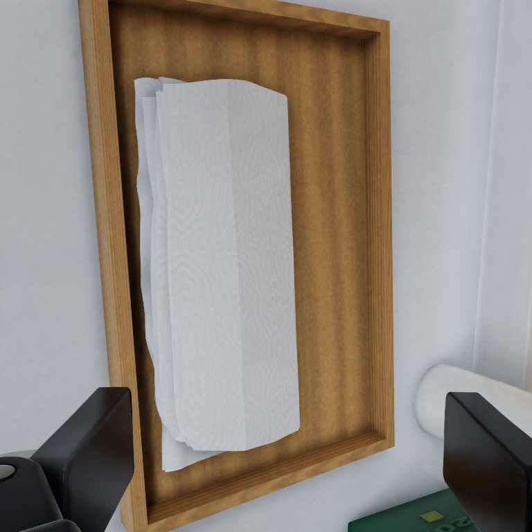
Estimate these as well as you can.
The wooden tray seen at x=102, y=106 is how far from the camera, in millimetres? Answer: 254 millimetres
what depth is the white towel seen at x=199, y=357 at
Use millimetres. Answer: 289 millimetres
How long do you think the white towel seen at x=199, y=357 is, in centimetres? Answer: 20.5 centimetres
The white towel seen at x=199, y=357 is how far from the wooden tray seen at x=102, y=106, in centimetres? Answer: 13.8 centimetres
